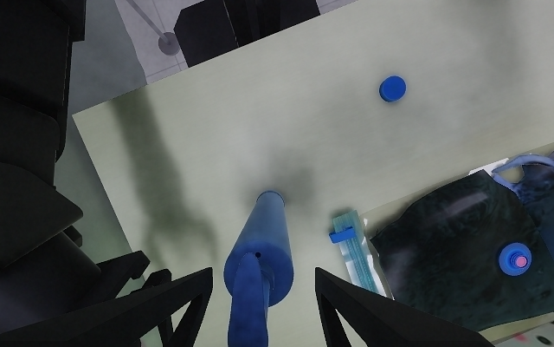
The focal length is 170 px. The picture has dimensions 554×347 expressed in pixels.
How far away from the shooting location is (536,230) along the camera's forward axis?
0.885 ft

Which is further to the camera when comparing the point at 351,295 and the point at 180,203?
the point at 180,203

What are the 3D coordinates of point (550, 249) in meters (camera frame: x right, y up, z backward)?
(0.427, -0.118, -0.273)

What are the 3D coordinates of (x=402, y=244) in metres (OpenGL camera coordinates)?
(0.183, -0.102, -0.253)

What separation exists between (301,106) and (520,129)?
13.67 inches

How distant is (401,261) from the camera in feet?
0.836

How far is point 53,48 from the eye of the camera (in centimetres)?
15.3

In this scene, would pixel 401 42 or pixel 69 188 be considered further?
pixel 401 42

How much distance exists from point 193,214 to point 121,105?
205 millimetres

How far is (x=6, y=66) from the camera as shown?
0.394 feet

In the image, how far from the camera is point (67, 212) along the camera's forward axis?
0.399ft

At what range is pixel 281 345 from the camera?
0.299 m

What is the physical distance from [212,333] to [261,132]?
349 mm

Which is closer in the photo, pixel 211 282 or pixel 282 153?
pixel 211 282

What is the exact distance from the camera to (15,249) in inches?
3.74

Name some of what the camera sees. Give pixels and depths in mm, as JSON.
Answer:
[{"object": "blue hand air pump", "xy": [265, 260], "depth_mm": 98}, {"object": "blue valve cap", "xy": [396, 85], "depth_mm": 263}]

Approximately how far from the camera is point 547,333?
28.4 centimetres

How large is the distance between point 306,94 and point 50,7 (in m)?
0.282
